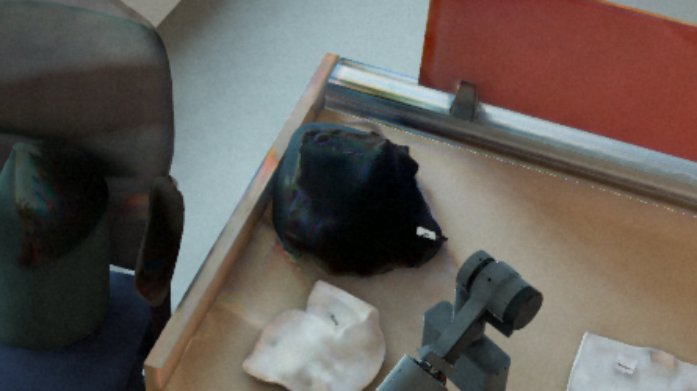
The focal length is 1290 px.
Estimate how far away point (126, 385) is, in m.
2.316
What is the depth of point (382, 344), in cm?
214.1
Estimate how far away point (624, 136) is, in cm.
242.9
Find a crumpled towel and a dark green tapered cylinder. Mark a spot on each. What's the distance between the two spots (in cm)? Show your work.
Crumpled towel: pixel (350, 341), depth: about 213.0 cm
Dark green tapered cylinder: pixel (66, 224), depth: about 223.0 cm
Difference across the image: about 52.3 cm
Depth difference = 223.0 - 213.0 = 10.0 cm
Total distance = sqrt(difference across the image^2 + depth difference^2) = sqrt(52.3^2 + 10.0^2) = 53.2 cm
